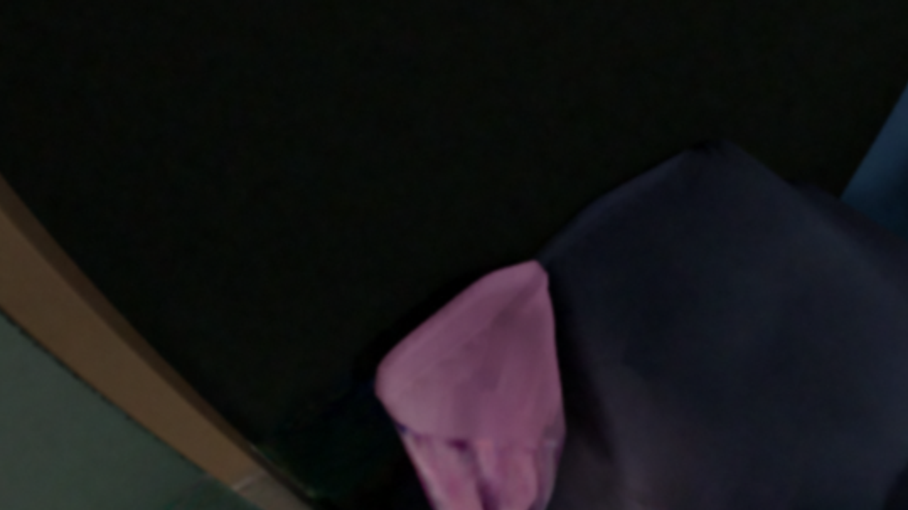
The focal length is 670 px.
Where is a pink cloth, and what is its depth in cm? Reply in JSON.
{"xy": [447, 376], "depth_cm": 27.5}
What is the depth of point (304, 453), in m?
0.296
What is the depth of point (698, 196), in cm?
31.4
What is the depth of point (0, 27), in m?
0.092
